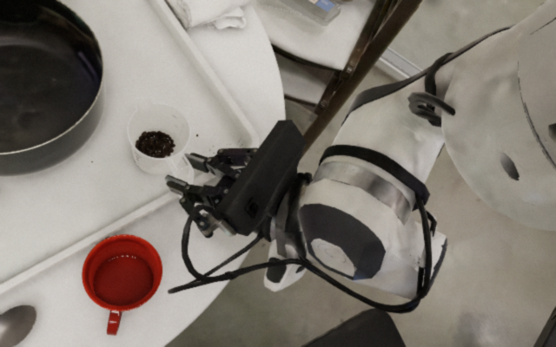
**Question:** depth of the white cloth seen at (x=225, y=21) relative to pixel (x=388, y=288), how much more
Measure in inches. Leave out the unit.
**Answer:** 13.3

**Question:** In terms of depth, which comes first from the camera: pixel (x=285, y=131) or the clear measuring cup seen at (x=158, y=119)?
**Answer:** pixel (x=285, y=131)

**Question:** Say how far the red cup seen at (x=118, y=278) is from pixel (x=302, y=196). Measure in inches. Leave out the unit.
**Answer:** 11.5

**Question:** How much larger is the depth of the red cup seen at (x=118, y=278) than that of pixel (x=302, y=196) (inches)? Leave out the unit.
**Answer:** 4.6

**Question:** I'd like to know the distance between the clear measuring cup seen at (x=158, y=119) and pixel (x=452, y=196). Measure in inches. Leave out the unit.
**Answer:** 53.3

